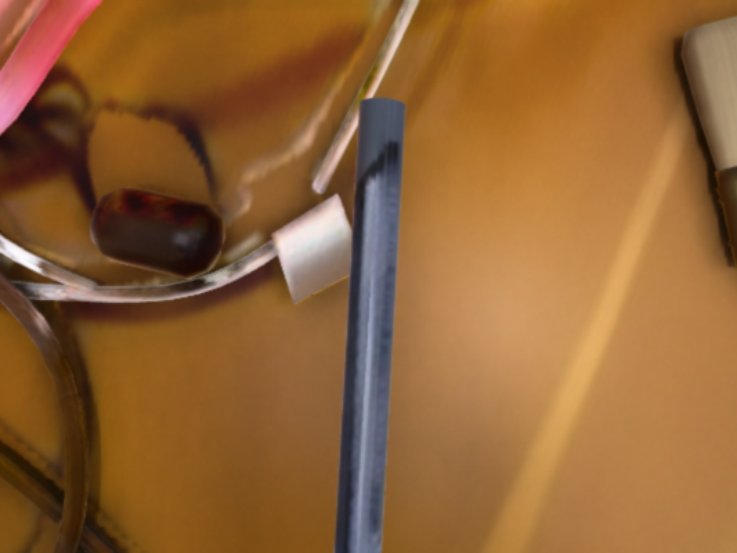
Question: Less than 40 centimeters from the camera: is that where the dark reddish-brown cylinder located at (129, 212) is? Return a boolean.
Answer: true

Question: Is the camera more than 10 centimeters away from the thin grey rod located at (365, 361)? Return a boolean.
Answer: false

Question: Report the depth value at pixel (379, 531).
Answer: ~8.7 centimeters

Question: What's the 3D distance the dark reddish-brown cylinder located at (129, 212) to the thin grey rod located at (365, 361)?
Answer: ~9.5 centimeters

